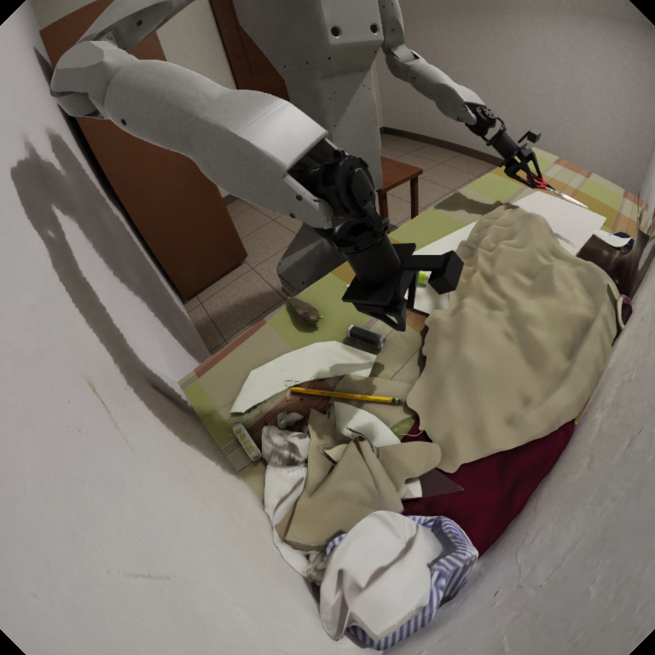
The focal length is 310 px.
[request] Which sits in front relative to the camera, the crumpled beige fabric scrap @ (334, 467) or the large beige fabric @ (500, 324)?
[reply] That would be the crumpled beige fabric scrap.
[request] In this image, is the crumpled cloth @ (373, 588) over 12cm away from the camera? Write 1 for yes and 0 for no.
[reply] 1
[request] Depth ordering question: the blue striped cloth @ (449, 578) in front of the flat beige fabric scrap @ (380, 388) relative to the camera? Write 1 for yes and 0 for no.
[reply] 1
